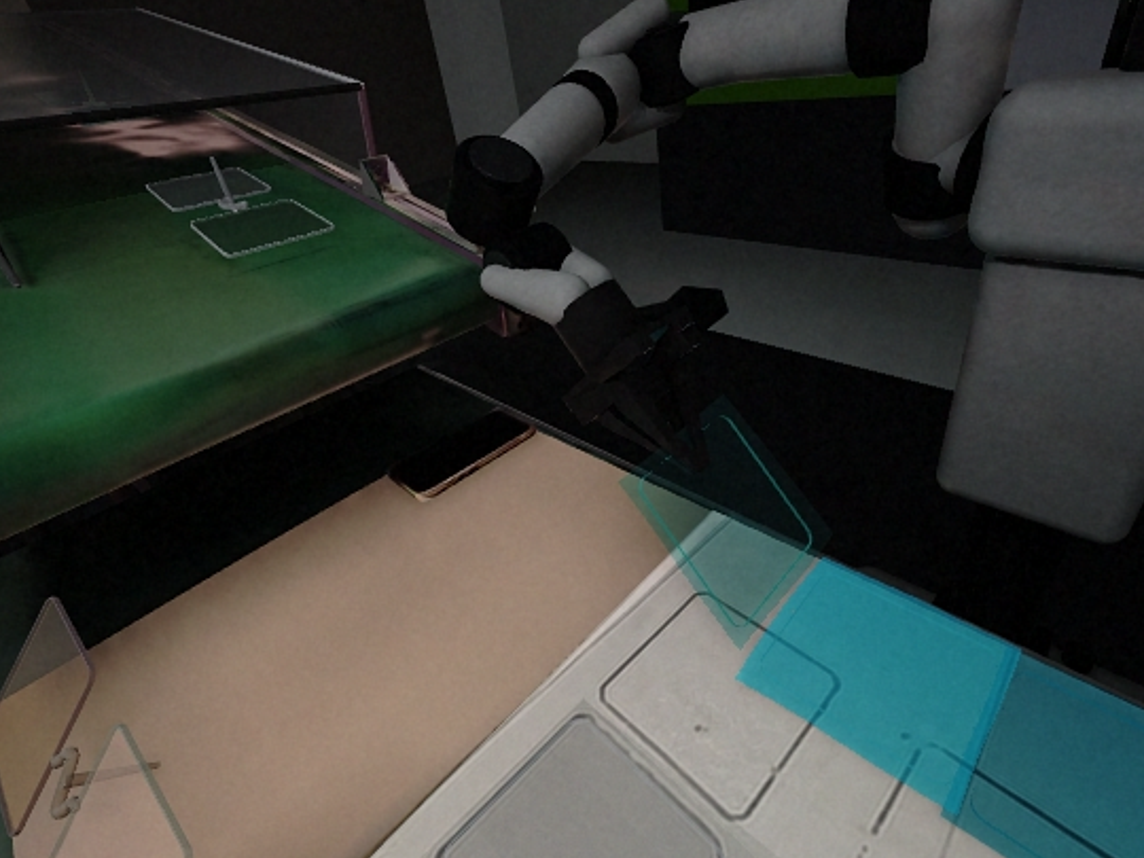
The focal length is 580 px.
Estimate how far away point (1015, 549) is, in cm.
73.9
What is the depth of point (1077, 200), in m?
0.432
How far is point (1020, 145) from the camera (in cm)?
44.0
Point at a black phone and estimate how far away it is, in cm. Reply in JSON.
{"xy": [426, 465], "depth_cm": 62.3}
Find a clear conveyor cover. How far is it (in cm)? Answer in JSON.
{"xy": [123, 45], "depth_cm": 74.4}
